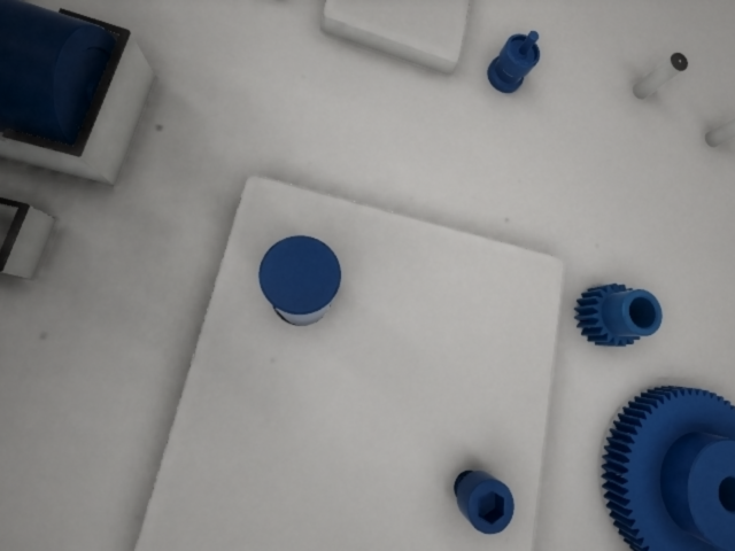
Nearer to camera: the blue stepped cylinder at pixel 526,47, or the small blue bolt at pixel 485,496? The small blue bolt, by the look of it.
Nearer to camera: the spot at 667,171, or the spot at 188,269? The spot at 188,269, by the look of it.
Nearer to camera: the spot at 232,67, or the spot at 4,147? The spot at 4,147, by the look of it.
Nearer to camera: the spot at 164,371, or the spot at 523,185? The spot at 164,371, by the look of it.
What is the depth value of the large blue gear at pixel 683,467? It's 120 mm away.
